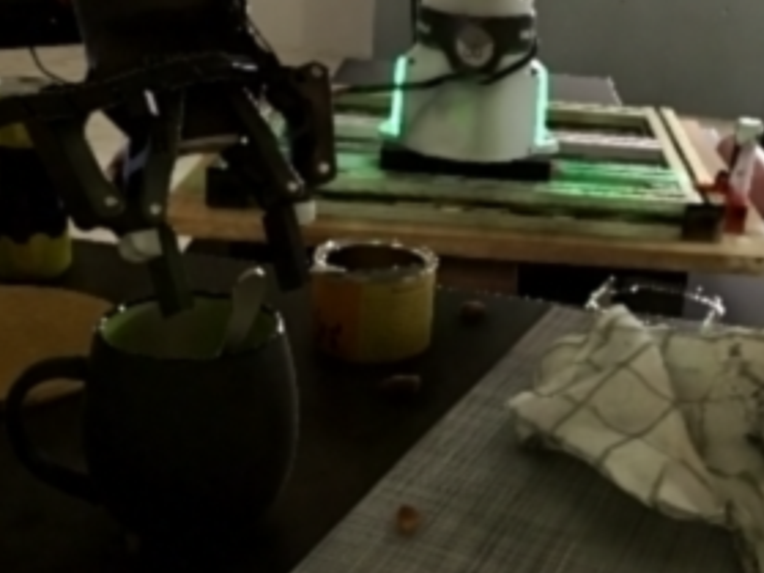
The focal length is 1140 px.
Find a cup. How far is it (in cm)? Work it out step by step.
Pixel: (217, 478)
Edge pixels: (2, 418), (297, 418)
Apparent size = 297 - 2 = 295 px
Physical size: about 13.8 cm
Distance from the camera = focal length * physical size / apparent size = 1140 * 13.8 / 295 = 53.3 cm
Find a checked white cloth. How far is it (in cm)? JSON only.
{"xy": [683, 448], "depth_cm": 61.6}
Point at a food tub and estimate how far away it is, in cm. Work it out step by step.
Pixel: (392, 311)
Edge pixels: (312, 301), (432, 301)
Apparent size = 432 - 312 = 120 px
Physical size: about 8.2 cm
Distance from the camera = focal length * physical size / apparent size = 1140 * 8.2 / 120 = 77.9 cm
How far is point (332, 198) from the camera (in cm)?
112.5
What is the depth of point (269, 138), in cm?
51.7
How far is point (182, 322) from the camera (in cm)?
59.9
